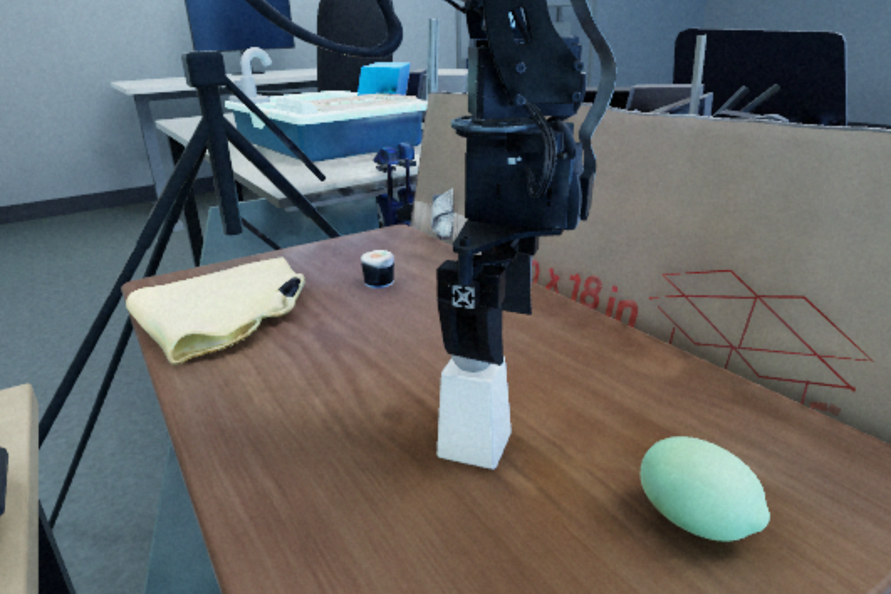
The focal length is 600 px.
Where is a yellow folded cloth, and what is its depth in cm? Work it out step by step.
Location: (229, 297)
Opposite edges: (144, 330), (300, 293)
Apparent size = sqrt((300 - 144)**2 + (330 - 293)**2) = 160 px
True size ~ 13.1 cm
Depth = focal length * true size / apparent size = 600 * 13.1 / 160 = 49.1 cm
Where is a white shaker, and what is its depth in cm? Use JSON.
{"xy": [462, 400], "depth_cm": 32.2}
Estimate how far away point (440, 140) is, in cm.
71.1
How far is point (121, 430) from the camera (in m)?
1.557
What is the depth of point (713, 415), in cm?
37.0
